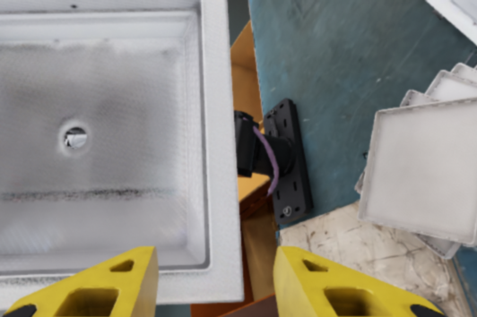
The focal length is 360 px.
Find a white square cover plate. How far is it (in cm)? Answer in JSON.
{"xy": [423, 177], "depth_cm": 33.7}
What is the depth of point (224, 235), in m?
0.141
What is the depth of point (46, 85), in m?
0.179
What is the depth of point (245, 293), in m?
1.365
